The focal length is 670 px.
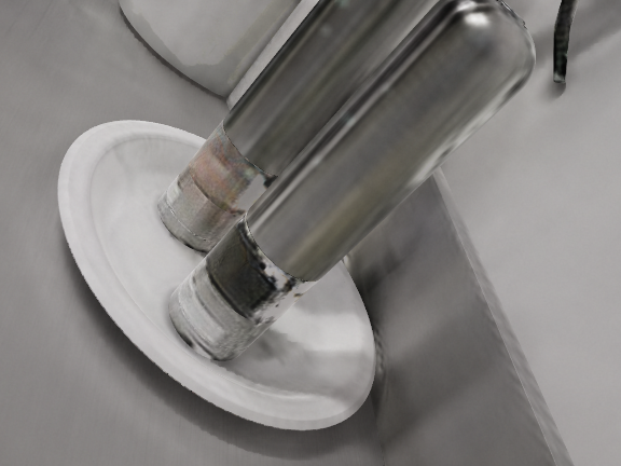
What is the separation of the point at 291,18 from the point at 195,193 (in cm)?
23.3

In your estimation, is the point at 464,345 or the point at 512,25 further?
the point at 464,345

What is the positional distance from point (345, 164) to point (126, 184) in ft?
0.556

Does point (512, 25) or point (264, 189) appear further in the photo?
point (264, 189)

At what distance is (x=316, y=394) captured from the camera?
14.44 inches

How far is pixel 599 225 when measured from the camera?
0.380 meters

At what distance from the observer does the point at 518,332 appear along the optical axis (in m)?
0.389

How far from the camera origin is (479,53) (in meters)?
0.260

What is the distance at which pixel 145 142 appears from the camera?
42.2 cm

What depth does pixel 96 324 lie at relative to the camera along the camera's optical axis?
12.52 inches

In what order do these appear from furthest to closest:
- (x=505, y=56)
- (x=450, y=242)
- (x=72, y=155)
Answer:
1. (x=450, y=242)
2. (x=72, y=155)
3. (x=505, y=56)

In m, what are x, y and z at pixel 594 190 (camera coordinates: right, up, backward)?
(0.164, 0.025, -0.395)

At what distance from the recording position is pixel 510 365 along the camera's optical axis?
1.181 feet

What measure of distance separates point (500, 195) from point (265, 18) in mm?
246

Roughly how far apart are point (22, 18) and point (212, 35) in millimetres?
153

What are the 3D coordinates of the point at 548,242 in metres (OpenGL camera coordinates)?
(0.141, -0.005, -0.404)

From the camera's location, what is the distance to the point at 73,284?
32.5 cm
